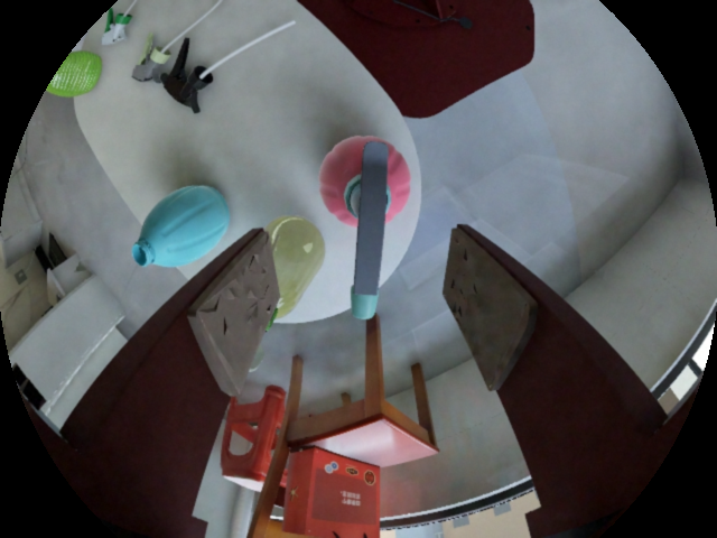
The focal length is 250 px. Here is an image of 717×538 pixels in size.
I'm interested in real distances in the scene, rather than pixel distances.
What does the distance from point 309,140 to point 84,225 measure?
137.0 centimetres

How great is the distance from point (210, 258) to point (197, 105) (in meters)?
0.22

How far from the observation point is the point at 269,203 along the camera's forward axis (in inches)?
11.52

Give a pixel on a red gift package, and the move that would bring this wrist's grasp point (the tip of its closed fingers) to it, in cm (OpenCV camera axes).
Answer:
(319, 489), offset (-10.7, 60.7, 41.7)

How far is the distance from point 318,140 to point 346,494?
2.826 feet

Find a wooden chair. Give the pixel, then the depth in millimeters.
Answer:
(366, 426), 524 millimeters

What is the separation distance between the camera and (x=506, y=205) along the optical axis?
691mm

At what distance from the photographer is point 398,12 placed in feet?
0.90

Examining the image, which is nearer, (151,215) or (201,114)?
(151,215)

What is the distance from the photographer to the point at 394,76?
13.73 inches

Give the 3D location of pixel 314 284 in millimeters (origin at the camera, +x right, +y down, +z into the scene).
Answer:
(-63, 21, 347)

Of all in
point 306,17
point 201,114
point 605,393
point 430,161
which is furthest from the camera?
point 430,161

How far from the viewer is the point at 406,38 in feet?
1.01

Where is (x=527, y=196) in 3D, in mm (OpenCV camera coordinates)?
(563, -241, 673)

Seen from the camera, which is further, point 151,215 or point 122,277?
point 122,277

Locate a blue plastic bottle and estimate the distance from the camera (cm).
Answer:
[182,215], 20.7 cm

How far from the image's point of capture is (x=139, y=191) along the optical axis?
27.0cm

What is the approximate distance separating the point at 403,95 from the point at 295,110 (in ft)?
0.78

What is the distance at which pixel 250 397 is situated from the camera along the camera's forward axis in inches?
45.76

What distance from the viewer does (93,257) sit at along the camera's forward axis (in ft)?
2.47
